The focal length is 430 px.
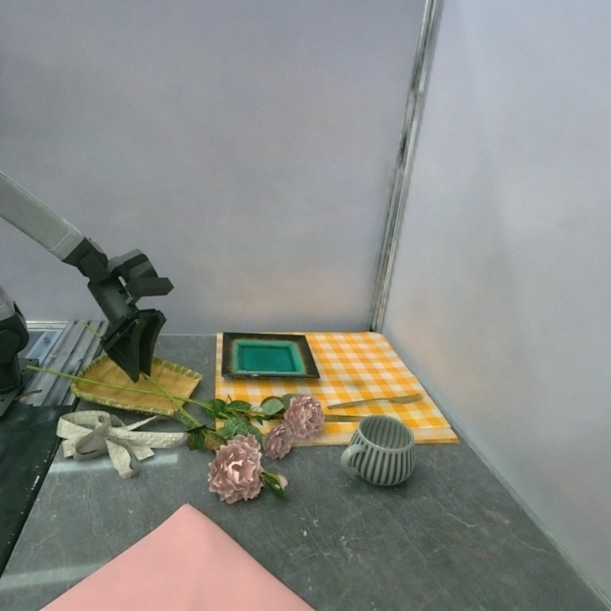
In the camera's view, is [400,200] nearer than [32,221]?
No

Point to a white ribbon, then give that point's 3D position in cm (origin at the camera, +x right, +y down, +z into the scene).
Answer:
[120, 436], at (-29.4, 20.8, 68.2)

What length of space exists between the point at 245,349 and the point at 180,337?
0.172 m

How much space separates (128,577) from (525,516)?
0.559 meters

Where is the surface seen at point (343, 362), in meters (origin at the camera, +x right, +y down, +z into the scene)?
(0.093, 0.137, 1.034)

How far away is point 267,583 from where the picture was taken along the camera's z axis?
496 mm

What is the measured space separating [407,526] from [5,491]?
55.6 centimetres

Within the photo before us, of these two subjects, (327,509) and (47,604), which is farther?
(327,509)

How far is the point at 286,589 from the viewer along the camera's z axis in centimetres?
49.4

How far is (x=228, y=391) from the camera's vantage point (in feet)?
2.813

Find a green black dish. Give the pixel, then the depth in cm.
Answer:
[242, 355], 99.5 cm

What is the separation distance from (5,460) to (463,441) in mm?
759

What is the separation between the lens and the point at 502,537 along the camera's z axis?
2.000ft

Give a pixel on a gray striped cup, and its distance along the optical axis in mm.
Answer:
(383,444), 747 mm

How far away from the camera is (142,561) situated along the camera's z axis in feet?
1.667

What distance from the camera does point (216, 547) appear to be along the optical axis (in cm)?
52.7

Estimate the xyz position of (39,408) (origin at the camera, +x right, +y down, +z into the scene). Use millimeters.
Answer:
(-464, 180, 750)

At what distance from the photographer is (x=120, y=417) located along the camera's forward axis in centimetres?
75.5

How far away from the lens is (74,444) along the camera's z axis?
0.654 m

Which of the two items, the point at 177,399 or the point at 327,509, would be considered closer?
the point at 327,509
